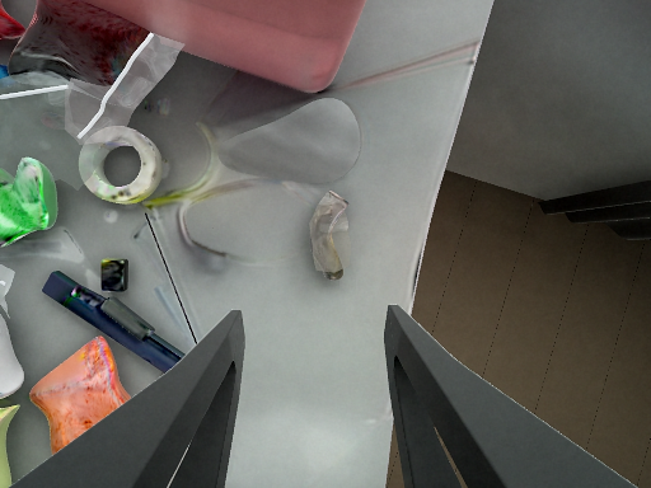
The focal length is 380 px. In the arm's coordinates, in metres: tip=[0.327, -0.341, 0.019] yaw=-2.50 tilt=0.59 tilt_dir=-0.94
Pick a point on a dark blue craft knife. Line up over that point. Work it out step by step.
Dark blue craft knife: at (64, 291)
Going straight down, the gripper lands at: (312, 286)
Gap right in the picture: about -0.135 m
Gap up in the picture: about -0.002 m
Picture right, in the arm's axes = (cos(yaw), sin(yaw)) = (cos(-2.50), sin(-2.50)) = (-0.801, -0.598)
Picture up, in the arm's axes = (-sin(yaw), cos(yaw)) = (0.598, -0.801)
Move = gap right * picture right + gap up * picture up = -0.135 * (-0.801, -0.598) + (-0.002) * (0.598, -0.801) = (0.107, 0.082) m
Target = tip + move = (0.327, -0.341) + (0.107, 0.082) = (0.434, -0.259) m
Length of the move = sqrt(0.107^2 + 0.082^2) = 0.135 m
Lined up already (within 0.02 m)? 0.135 >= 0.02, so no
